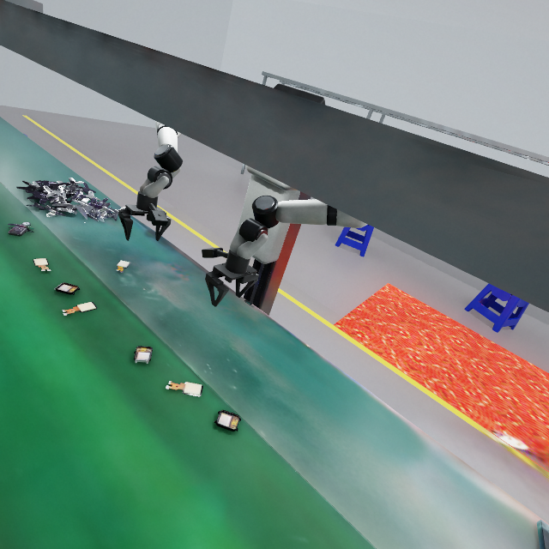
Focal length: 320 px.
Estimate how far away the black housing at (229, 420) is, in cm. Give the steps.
True size ≈ 4.6 cm
Endpoints: (217, 416), (238, 424)
Size in the image = √((238 − 217)² + (424 − 416)²) = 22 px
Distance from the camera = focal length × true size / size in the image = 320 × 4.6 / 22 = 66.9 cm
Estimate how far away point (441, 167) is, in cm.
54.3
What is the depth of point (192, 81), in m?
0.83
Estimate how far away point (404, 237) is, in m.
0.60
